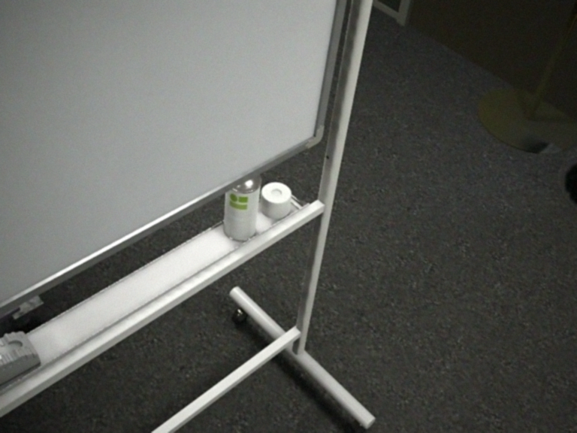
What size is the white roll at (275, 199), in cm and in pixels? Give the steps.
True span ~ 7.4 cm
Endpoints: (275, 182), (275, 218)
Span in pixels = 218 - 182 = 36 px
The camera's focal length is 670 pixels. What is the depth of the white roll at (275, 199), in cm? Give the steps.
Depth = focal length * true span / span in pixels = 670 * 7.4 / 36 = 137.7 cm
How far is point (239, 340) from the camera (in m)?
1.95
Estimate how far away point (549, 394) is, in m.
1.92
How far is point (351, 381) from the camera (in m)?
1.89
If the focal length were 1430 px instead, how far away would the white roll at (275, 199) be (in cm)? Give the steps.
Depth = focal length * true span / span in pixels = 1430 * 7.4 / 36 = 293.9 cm
